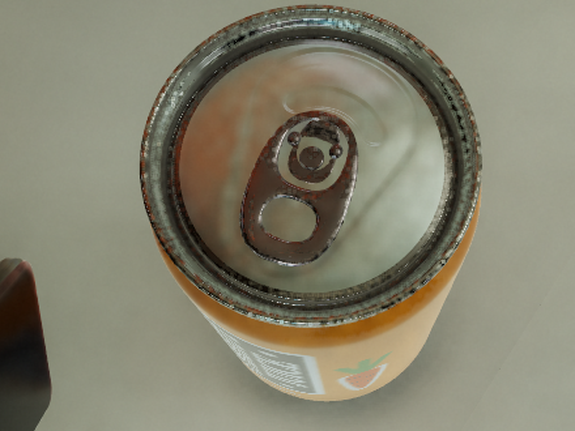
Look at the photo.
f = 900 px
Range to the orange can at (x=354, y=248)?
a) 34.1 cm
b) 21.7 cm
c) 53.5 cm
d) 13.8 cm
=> d) 13.8 cm
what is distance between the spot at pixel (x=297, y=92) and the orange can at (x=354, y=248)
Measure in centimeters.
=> 2.8 cm
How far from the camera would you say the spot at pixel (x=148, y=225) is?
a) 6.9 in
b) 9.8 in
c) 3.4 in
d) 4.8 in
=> b) 9.8 in
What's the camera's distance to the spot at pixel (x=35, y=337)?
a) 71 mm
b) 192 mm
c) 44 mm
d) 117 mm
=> d) 117 mm
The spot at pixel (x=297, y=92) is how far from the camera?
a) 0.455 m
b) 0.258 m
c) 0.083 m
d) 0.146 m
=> d) 0.146 m
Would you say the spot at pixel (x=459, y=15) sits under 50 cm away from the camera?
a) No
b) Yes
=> b) Yes
